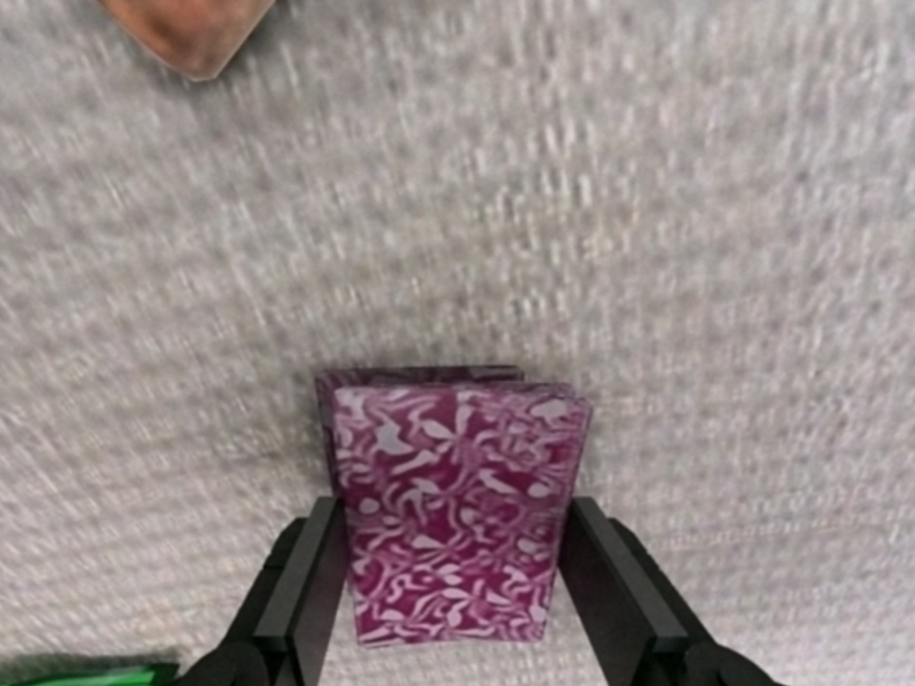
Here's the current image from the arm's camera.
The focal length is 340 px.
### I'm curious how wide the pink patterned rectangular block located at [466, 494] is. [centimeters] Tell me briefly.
The width of the pink patterned rectangular block located at [466, 494] is 5.8 centimetres.

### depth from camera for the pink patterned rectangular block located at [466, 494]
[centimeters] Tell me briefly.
The camera is separated from the pink patterned rectangular block located at [466, 494] by 8.8 centimetres.

